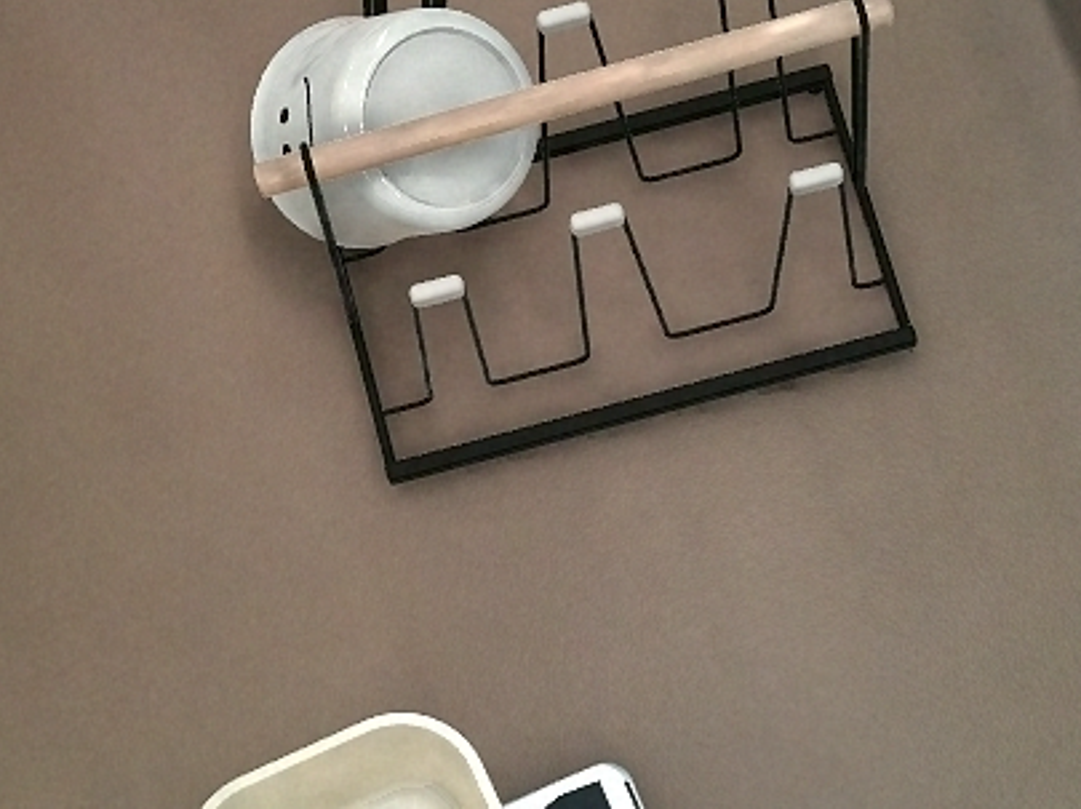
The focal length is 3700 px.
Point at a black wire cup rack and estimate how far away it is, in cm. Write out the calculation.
Position in the image: (503, 321)
Endpoints: (339, 281), (867, 141)
Size in pixels = sqrt((867 - 339)^2 + (281 - 141)^2) = 546 px
Physical size: about 23.2 cm
Depth = focal length * physical size / size in pixels = 3700 * 23.2 / 546 = 157.2 cm
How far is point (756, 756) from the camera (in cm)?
149.4
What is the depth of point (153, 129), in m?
1.619
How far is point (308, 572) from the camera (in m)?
1.537
